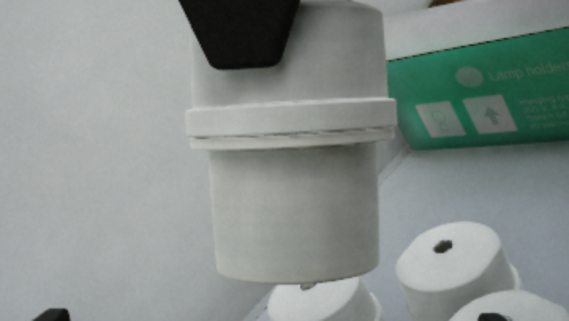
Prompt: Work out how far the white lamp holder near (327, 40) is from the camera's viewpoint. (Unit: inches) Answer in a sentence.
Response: Along the camera's viewing axis, the white lamp holder near (327, 40) is 5.6 inches out.

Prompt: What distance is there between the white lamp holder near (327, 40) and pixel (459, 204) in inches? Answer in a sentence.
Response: Taking depth into account, the white lamp holder near (327, 40) and pixel (459, 204) are 12.2 inches apart.

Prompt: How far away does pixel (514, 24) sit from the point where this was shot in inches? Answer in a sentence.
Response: Pixel (514, 24) is at a depth of 16.3 inches.

